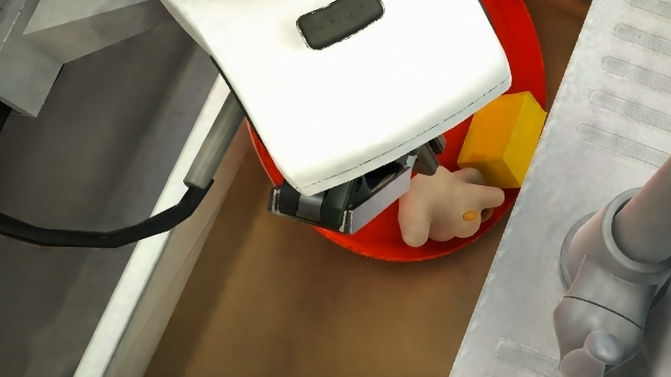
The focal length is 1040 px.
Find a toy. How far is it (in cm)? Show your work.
Pixel: (447, 214)
Endpoints: (399, 211), (503, 191)
Size in the image = sqrt((503 - 399)^2 + (211 - 191)^2) = 106 px
True size ≈ 5.6 cm
Distance = focal length * true size / size in the image = 1040 * 5.6 / 106 = 54.9 cm
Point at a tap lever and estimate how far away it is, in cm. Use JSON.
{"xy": [609, 347], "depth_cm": 35.7}
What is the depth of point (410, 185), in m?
0.537
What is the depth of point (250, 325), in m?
0.553
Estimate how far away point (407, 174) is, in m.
0.414
